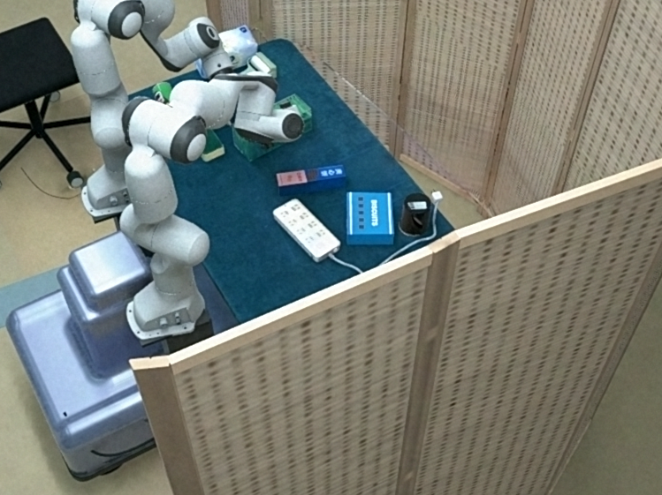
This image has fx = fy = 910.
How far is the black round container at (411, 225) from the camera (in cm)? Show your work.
Actual span: about 13.0 cm
Edge pixels: (412, 236), (418, 193)
Span in the image = sqrt((418 - 412)^2 + (236 - 193)^2) = 43 px
Distance = focal length * actual span / span in the image = 910 * 13.0 / 43 = 275.1 cm
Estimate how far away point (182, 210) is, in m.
2.87
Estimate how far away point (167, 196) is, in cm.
218.9
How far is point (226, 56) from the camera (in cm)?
281.9
